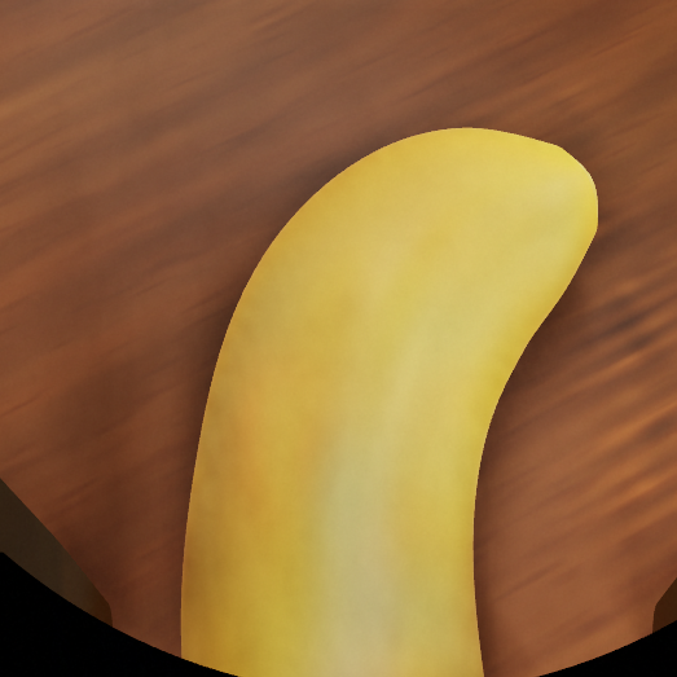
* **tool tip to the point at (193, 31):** 8.5 centimetres
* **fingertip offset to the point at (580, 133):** 2.6 centimetres right, 5.2 centimetres up and 4.1 centimetres forward
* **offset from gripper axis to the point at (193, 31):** 2.5 centimetres left and 6.6 centimetres up
